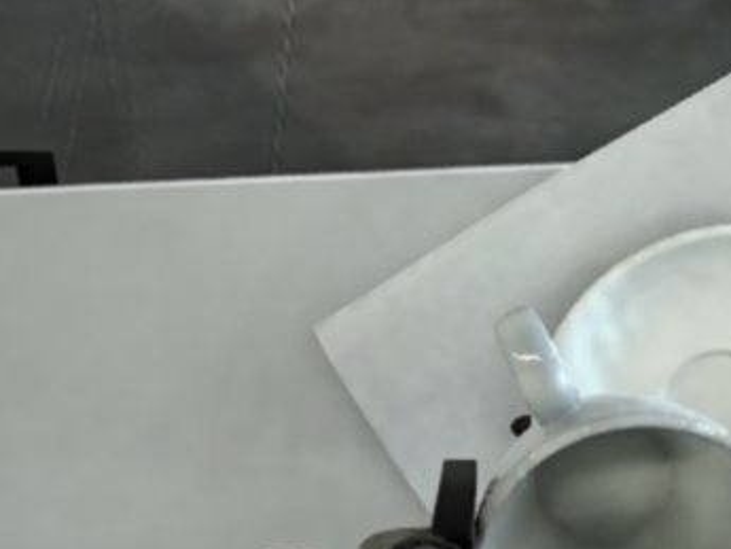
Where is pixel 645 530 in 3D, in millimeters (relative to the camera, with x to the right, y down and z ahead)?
(67, 62, 171)

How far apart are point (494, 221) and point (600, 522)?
0.098m

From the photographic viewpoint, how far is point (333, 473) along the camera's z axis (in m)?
0.256

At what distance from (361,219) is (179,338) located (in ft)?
0.229

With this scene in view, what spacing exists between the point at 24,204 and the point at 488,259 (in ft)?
0.465

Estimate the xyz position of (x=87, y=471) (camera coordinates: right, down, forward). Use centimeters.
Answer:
(-8.9, 6.6, 26.9)

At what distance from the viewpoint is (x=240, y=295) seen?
25.1 centimetres

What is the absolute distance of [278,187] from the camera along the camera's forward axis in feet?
0.800

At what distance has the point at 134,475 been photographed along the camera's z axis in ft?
0.875

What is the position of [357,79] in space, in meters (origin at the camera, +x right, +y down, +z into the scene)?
(-0.005, -0.263, 1.086)

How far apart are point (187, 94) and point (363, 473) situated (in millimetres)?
954

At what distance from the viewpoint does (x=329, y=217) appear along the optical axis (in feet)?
0.796

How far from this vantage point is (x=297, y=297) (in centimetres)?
24.8

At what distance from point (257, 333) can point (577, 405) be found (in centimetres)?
13.7

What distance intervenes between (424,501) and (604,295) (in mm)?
92

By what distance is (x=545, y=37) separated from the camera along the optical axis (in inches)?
40.73

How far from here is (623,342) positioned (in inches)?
8.80

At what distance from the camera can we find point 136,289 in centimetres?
25.6
